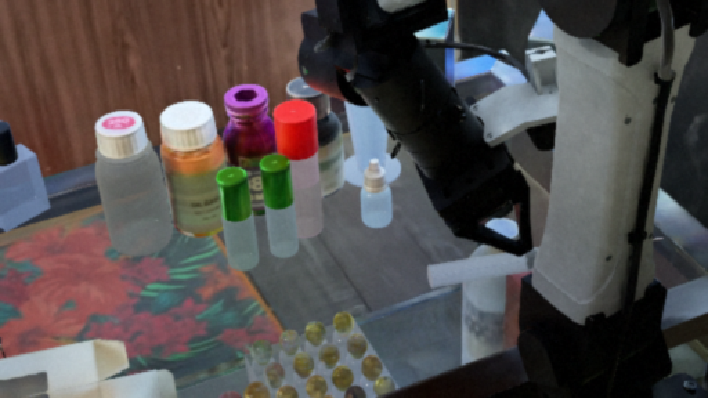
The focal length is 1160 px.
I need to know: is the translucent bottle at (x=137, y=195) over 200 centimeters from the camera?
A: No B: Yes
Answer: A
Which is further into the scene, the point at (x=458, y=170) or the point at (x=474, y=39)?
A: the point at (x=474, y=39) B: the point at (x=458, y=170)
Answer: A
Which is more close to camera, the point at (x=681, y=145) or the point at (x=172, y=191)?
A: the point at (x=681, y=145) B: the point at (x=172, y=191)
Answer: B
